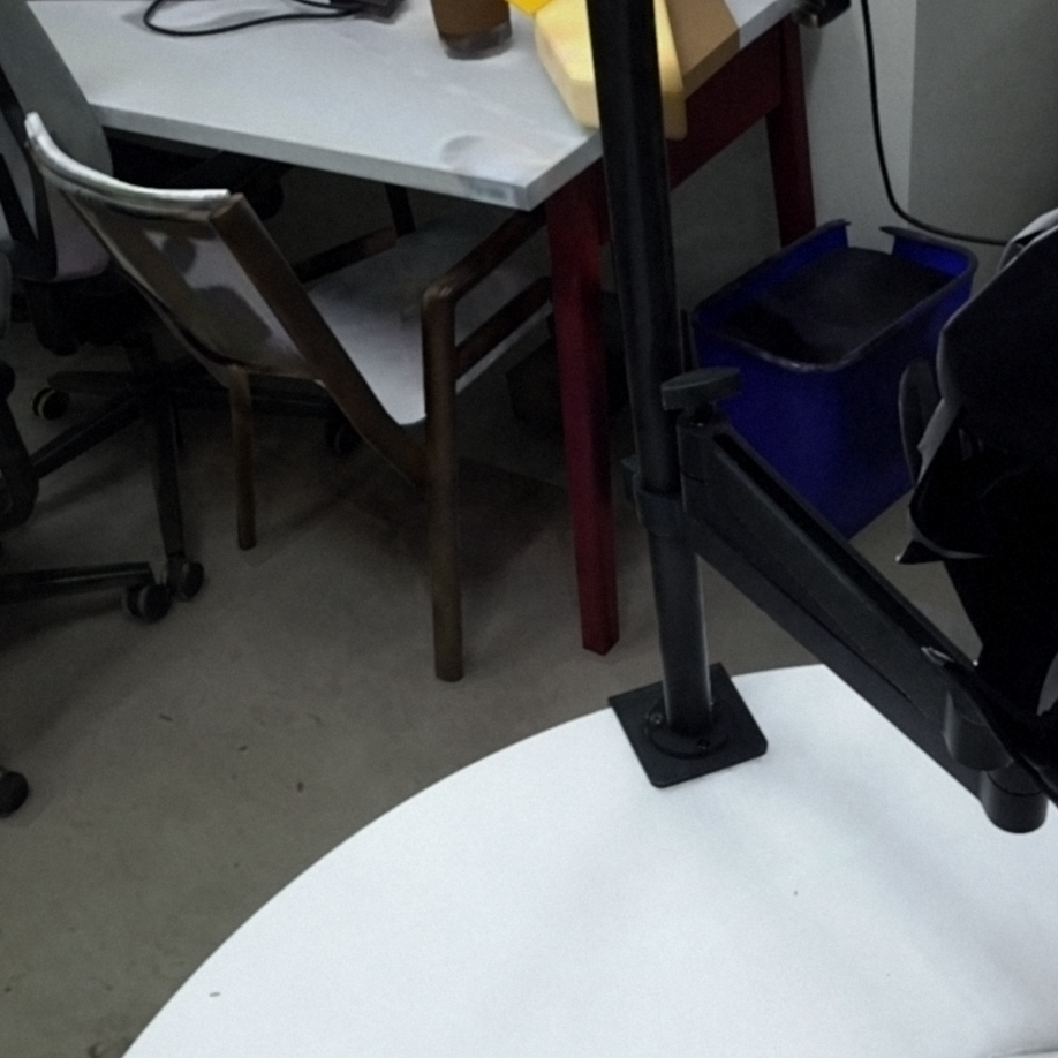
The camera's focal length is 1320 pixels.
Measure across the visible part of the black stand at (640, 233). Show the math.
Physical size: about 2.7 cm
Opposite edges: (612, 237), (672, 230)
Size in pixels = sqrt((672 - 612)^2 + (237 - 230)^2) = 60 px
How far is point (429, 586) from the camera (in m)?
2.054
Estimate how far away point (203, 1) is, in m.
1.897
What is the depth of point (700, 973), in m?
0.699
